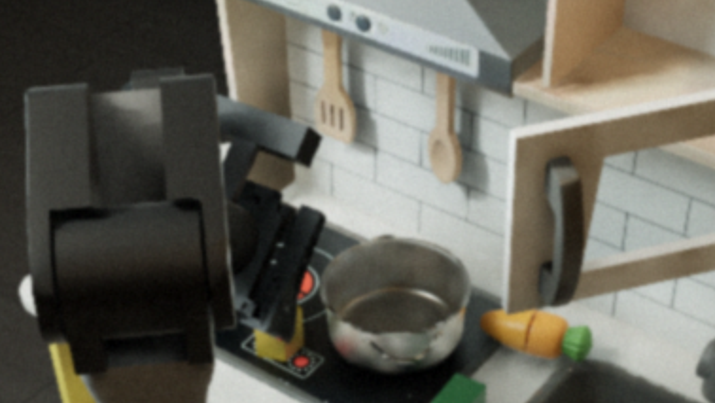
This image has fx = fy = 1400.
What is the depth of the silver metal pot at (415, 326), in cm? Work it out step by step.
Actual span ≈ 11.7 cm
Edge pixels: (320, 293), (463, 316)
Span in the image = √((463 - 320)² + (316 - 293)²) = 145 px
Depth = focal length × actual span / span in the image = 1400 × 11.7 / 145 = 113.0 cm
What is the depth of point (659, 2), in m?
0.978
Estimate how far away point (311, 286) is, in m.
1.214
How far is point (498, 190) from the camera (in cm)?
117.3
